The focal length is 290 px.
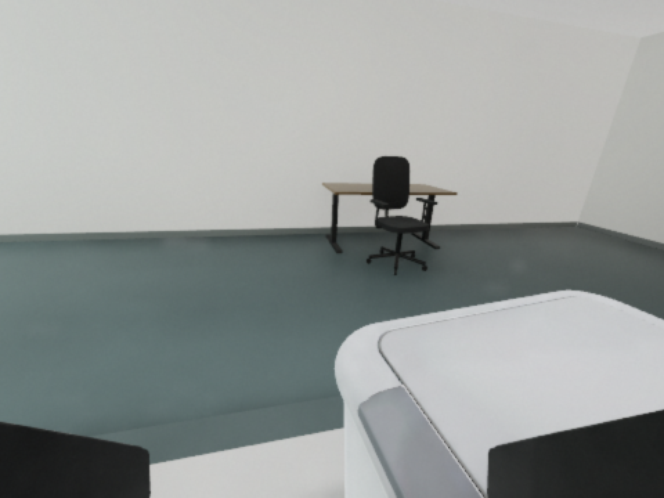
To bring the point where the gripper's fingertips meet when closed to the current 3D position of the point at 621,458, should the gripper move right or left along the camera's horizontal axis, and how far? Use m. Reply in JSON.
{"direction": "right", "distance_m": 0.038}

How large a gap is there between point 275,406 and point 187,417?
399 millimetres

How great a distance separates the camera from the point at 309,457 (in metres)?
0.438

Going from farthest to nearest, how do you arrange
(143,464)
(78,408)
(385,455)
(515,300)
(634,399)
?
(78,408), (515,300), (634,399), (385,455), (143,464)

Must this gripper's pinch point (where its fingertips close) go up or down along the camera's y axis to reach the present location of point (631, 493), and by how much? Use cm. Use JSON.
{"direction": "up", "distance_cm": 2.1}

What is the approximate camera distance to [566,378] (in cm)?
14.1

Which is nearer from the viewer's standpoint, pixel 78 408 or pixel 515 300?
pixel 515 300

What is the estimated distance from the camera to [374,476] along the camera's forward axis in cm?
12.9

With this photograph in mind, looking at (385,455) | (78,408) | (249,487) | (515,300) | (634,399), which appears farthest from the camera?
(78,408)

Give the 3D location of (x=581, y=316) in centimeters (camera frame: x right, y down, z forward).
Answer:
(17.3, 4.8, 19.7)

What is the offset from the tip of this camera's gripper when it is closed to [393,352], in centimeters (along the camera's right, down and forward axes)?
(3.6, 0.8, 9.2)

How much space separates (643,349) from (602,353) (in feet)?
0.097

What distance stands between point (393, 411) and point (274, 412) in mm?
1458

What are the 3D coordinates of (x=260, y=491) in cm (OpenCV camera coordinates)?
(-9.8, 33.8, 39.2)

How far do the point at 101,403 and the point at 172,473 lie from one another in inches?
53.71

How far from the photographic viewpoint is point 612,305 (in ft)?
0.707

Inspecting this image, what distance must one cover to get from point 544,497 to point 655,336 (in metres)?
0.214

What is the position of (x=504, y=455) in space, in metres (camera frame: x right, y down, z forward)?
(0.034, 0.042, 0.056)

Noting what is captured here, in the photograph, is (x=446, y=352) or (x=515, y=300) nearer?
(x=446, y=352)

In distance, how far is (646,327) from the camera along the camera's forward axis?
187 millimetres

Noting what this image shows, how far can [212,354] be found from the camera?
1708 mm

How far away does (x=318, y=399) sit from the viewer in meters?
1.438

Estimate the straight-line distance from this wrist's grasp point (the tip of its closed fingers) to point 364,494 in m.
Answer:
0.118

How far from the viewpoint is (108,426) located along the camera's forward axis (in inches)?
49.66

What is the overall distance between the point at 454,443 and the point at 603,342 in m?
0.133

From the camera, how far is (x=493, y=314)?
19.5 cm

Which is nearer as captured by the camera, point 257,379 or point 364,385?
point 364,385
